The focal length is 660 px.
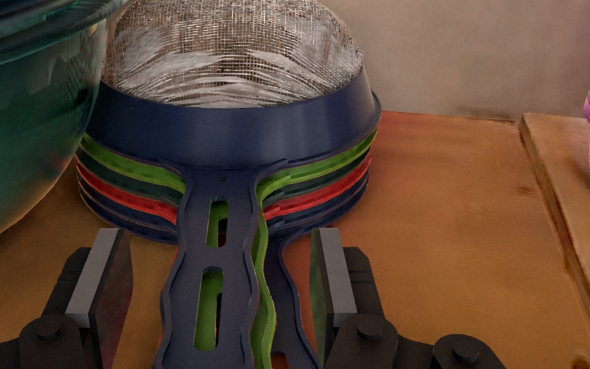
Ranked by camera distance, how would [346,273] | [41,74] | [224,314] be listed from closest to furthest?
1. [346,273]
2. [224,314]
3. [41,74]

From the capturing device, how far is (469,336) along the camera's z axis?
137mm

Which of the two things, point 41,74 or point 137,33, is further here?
point 137,33

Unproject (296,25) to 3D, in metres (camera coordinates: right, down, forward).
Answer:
(0.001, -0.067, 0.278)

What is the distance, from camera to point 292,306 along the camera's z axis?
0.807 ft

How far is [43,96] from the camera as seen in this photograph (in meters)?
0.213

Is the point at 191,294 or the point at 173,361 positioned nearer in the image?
the point at 173,361

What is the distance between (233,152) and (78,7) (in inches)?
3.27

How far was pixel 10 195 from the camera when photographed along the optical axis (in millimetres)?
224

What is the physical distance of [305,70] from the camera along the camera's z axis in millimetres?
273

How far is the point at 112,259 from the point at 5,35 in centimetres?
8.0

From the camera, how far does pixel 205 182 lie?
9.98 inches

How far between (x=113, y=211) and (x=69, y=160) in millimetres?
33

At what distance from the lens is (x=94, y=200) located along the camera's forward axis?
294 mm

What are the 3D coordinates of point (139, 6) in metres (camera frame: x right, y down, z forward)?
(-0.070, -0.080, 0.292)

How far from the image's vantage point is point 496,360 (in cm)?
13.2

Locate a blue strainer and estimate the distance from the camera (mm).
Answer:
[181,146], 264 mm

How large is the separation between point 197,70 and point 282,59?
35 millimetres
